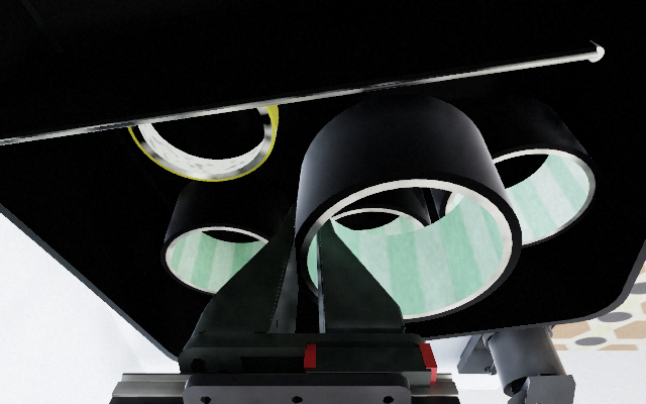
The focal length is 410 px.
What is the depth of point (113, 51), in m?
0.206
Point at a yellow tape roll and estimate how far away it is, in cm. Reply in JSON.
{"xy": [224, 168], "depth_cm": 26.9}
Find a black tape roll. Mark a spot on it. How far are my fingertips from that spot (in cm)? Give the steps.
Where the fingertips would meet: at (310, 230), depth ~ 18.1 cm
Black tape roll: at (357, 143), depth ~ 14.5 cm
Ahead = object depth - fingertip depth = 14.5 - 18.1 = -3.6 cm
Right of the fingertips ~ 1.8 cm
Down from the fingertips ~ -3.3 cm
Straight-line distance = sqrt(ahead**2 + right**2 + down**2) = sqrt((-3.6)**2 + 1.8**2 + (-3.3)**2) = 5.2 cm
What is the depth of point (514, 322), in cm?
26.3
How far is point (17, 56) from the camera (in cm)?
20.3
